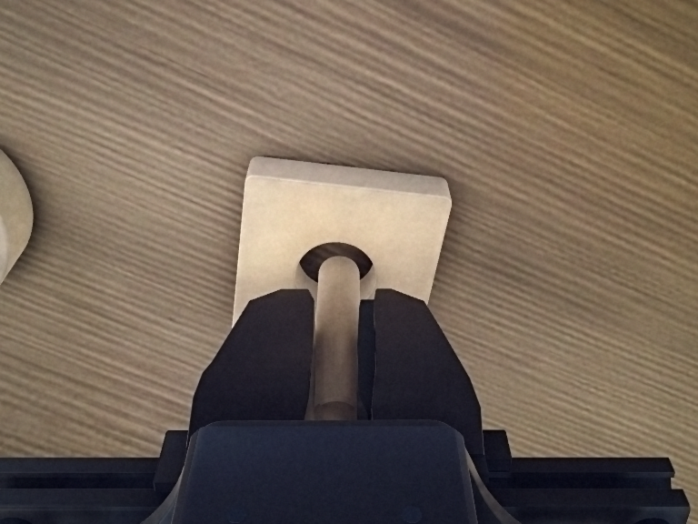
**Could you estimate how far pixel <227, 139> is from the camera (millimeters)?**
I'd estimate 175 millimeters.

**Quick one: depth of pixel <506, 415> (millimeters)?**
The depth is 215 millimeters.

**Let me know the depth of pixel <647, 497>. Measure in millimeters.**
The depth is 116 millimeters.

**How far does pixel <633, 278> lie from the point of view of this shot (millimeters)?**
It's roughly 193 millimeters from the lens.

